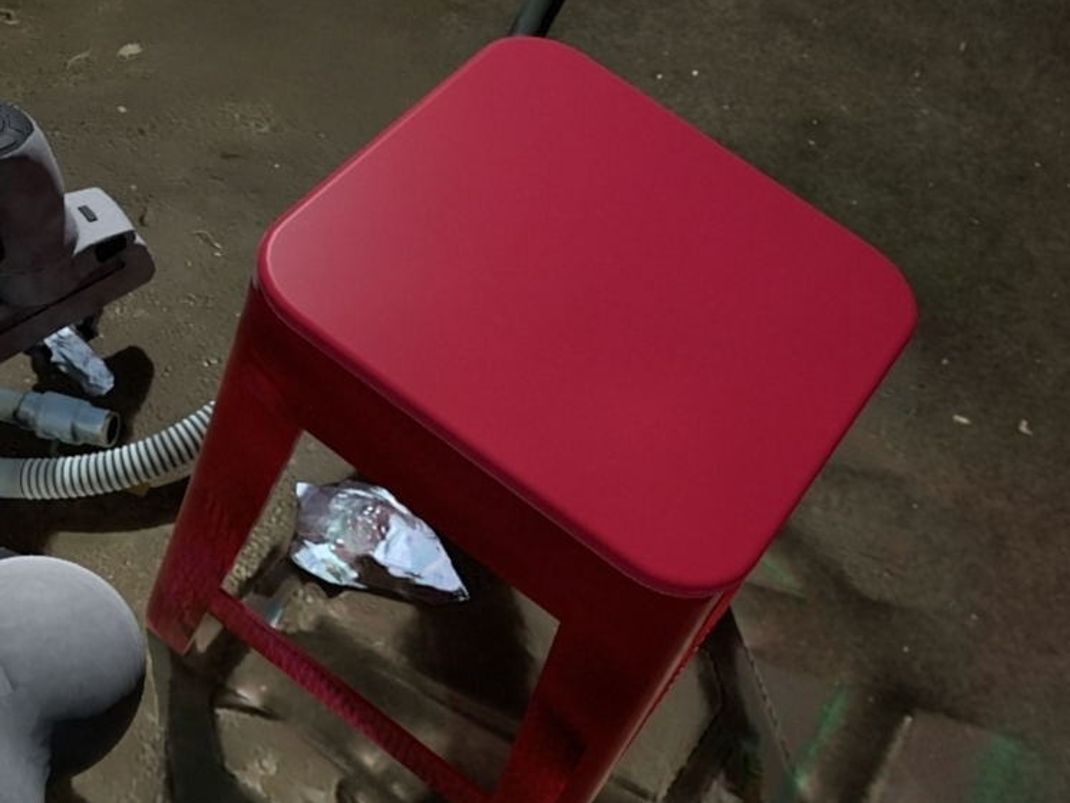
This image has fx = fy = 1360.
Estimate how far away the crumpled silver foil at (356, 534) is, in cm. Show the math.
Physical span ≈ 14.0 cm
Edge pixels: (295, 520), (445, 555)
Apparent span = √((445 − 295)² + (555 − 520)²) = 154 px
Distance = focal length × physical span ÷ apparent span = 1360 × 14.0 ÷ 154 = 123.6 cm
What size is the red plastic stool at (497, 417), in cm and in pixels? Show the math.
Physical span ≈ 50.1 cm
Edge pixels: (309, 693), (695, 129)
Apparent span = √((695 − 309)² + (693 − 129)²) = 683 px
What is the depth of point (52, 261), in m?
1.138
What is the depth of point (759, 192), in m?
0.896
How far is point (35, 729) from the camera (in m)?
0.564
